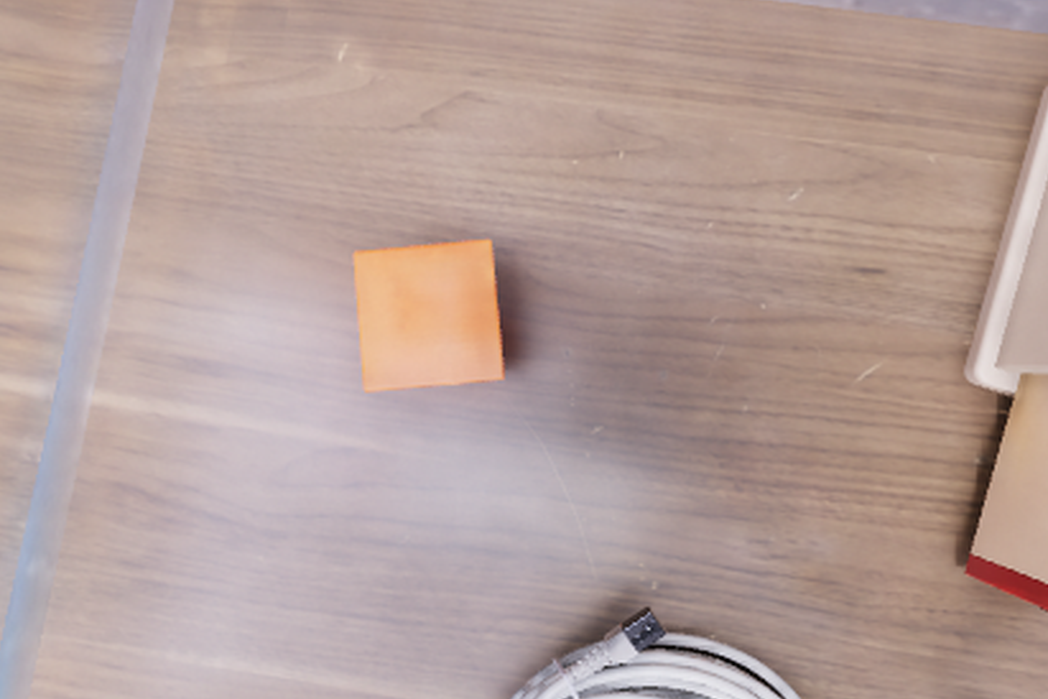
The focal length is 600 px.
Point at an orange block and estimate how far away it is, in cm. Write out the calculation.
Location: (452, 315)
Endpoints: (421, 245), (434, 385)
Apparent size = √((434 - 421)² + (385 - 245)²) = 141 px
Real size ≈ 5.3 cm
Distance = focal length × real size / apparent size = 600 × 5.3 / 141 = 22.6 cm
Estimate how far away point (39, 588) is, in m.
0.274
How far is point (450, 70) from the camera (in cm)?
28.9
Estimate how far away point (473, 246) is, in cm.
22.9
